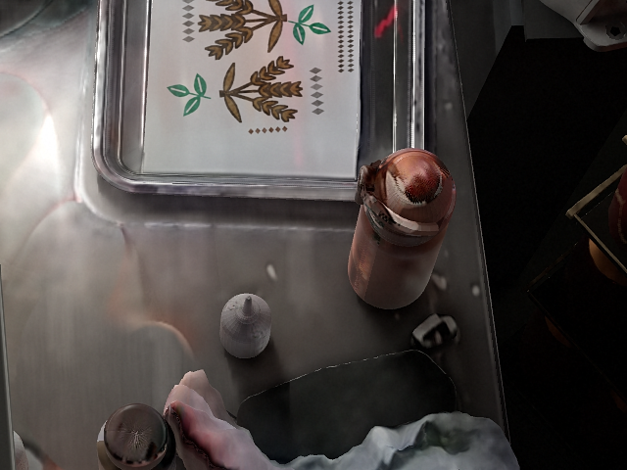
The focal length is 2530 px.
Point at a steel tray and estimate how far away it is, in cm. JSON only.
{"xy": [115, 124], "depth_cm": 196.1}
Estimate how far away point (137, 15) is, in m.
1.996
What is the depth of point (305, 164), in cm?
196.4
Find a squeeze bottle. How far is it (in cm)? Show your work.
Position in the image: (237, 330)
Opposite edges: (220, 324), (271, 327)
Size in pixels = √((271 - 220)² + (327 - 324)²) = 51 px
Actual size ≈ 3.8 cm
Depth = focal length · actual size / size in pixels = 2530 · 3.8 / 51 = 188.5 cm
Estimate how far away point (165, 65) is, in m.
1.983
